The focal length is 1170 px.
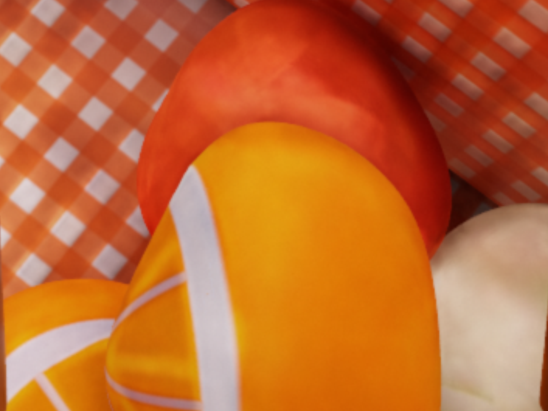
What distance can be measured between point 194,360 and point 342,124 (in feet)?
0.180

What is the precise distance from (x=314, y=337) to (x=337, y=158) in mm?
26

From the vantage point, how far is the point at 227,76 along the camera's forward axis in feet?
0.593

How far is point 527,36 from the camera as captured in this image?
7.06 inches

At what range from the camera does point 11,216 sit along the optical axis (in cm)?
22.7

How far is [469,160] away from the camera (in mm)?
229

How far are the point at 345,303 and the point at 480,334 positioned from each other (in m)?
0.047

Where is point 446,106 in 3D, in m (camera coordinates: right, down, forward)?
(0.031, -0.018, 0.215)

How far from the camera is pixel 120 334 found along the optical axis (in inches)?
6.14

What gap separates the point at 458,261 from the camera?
199 mm

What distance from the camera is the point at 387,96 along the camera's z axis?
7.70 inches

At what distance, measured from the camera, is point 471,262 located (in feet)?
0.646

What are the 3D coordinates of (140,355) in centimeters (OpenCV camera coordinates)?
(-1.7, 1.9, 15.0)
